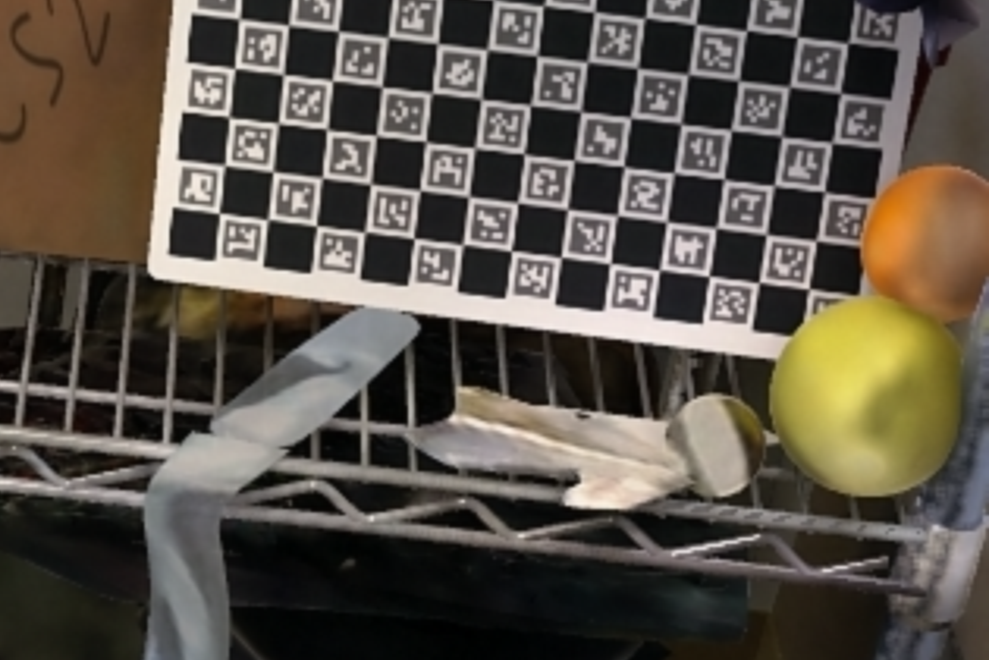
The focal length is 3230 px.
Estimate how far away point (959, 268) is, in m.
1.26
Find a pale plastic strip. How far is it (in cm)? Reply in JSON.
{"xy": [277, 403], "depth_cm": 131.7}
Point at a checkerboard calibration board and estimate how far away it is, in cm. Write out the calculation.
Location: (544, 95)
Endpoints: (169, 33), (906, 119)
Size in the image = sqrt((906 - 169)^2 + (119 - 33)^2) = 742 px
Physical size: about 29.5 cm
Distance = focal length * physical size / size in the image = 3230 * 29.5 / 742 = 128.4 cm
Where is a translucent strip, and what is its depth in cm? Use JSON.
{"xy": [196, 595], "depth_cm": 131.2}
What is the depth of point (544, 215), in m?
1.31
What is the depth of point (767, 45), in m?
1.28
